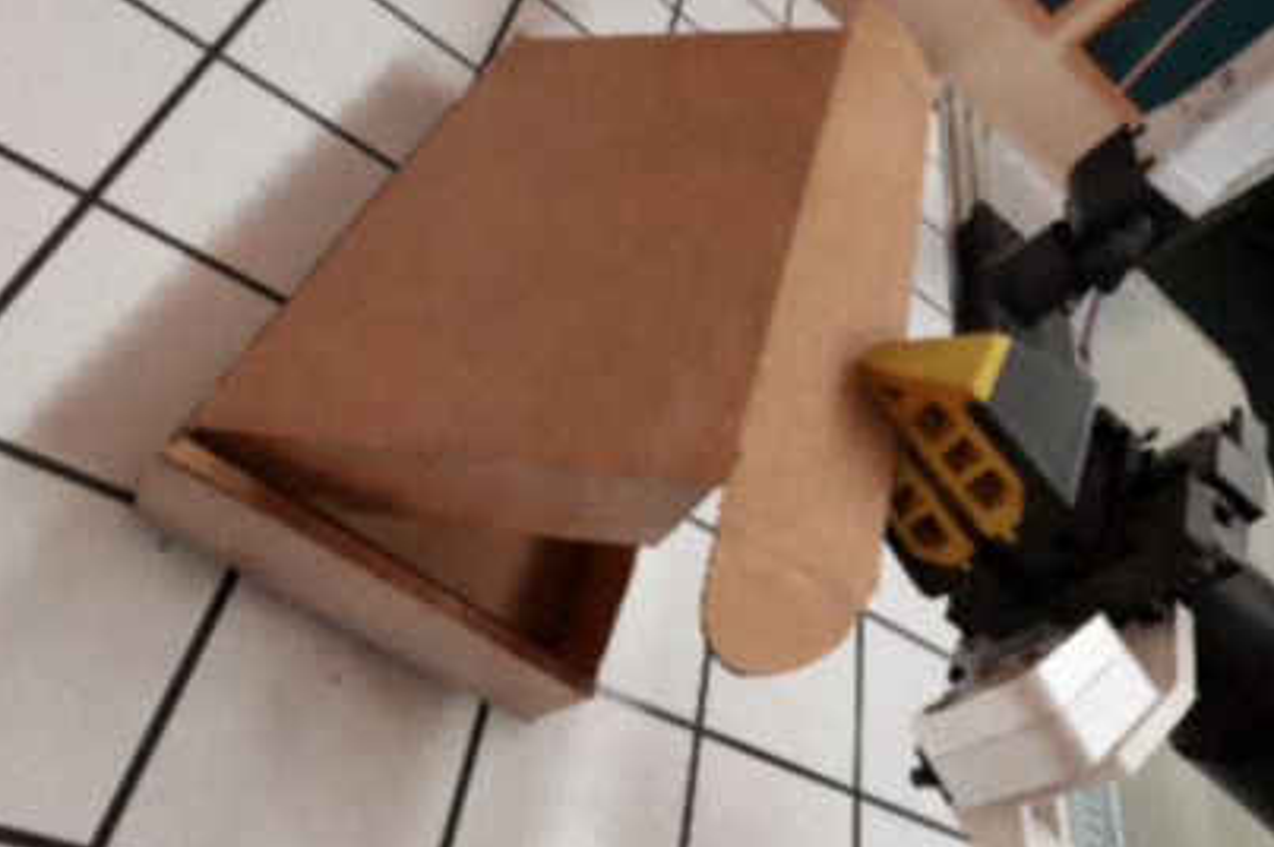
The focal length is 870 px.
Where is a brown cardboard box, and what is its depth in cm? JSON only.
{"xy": [374, 444], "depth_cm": 23.6}
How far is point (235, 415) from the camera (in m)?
0.251
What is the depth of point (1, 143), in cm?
30.5
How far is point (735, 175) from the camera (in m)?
0.305
